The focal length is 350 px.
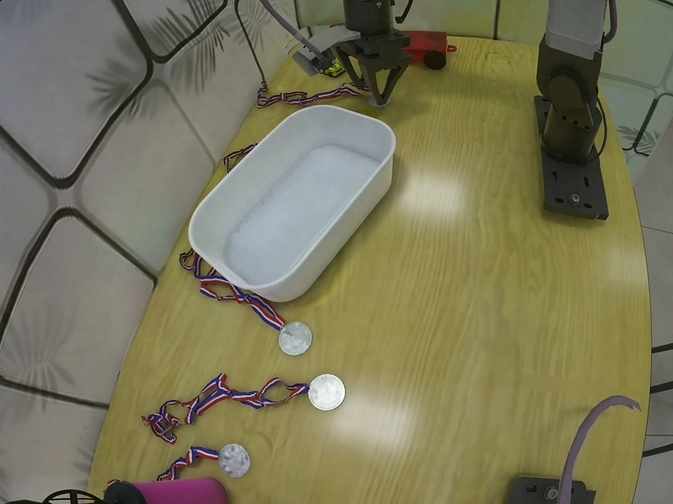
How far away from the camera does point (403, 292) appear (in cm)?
34.4

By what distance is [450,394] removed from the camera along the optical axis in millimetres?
284

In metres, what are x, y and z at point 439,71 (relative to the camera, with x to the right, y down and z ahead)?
(0.174, -0.305, 0.510)

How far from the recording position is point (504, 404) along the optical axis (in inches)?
10.49

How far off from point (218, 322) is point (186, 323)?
0.048 meters

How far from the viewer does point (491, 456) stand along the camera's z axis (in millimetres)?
247

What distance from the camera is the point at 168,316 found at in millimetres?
394

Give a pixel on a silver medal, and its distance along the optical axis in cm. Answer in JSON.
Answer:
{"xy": [276, 323], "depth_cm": 35.5}

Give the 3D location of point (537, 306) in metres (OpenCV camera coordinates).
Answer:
(0.200, 0.055, 0.301)

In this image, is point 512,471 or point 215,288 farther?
point 215,288

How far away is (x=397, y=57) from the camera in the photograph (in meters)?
0.365

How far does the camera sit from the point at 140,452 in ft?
1.024

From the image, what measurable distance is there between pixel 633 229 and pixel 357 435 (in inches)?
15.36

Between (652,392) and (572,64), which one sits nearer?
(572,64)

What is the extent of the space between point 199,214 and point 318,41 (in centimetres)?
25.5

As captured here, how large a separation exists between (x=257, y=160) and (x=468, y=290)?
29.0 centimetres

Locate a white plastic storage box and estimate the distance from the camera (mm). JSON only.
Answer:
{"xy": [343, 162], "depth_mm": 446}

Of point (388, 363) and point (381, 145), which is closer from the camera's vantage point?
point (388, 363)

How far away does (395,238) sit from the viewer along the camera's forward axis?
1.232 ft
